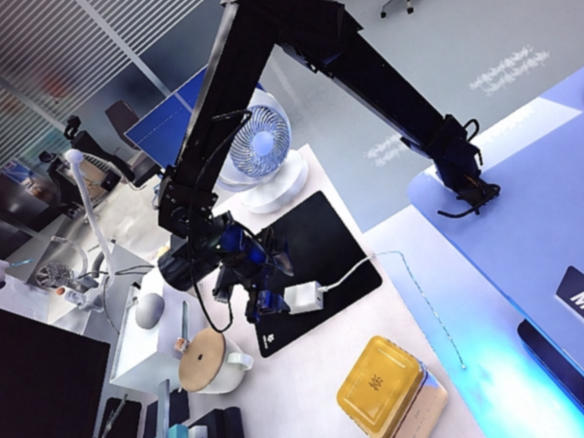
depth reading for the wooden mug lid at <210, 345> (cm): 51
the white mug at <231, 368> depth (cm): 49
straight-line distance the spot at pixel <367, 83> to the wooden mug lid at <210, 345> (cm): 47
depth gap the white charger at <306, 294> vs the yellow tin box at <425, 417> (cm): 20
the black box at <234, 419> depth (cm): 46
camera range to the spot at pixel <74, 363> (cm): 42
